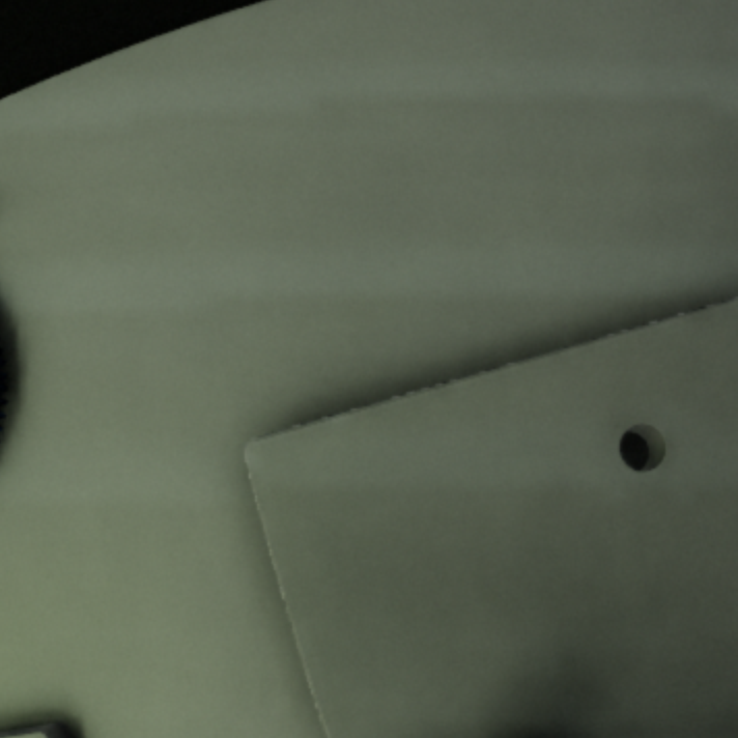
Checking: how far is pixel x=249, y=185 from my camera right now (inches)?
7.0 inches

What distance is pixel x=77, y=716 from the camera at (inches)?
6.3 inches

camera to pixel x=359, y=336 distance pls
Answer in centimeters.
16.8 centimeters

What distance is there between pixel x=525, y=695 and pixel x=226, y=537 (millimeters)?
70 millimeters

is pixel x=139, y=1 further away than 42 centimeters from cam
No

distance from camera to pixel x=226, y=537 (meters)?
0.164 meters

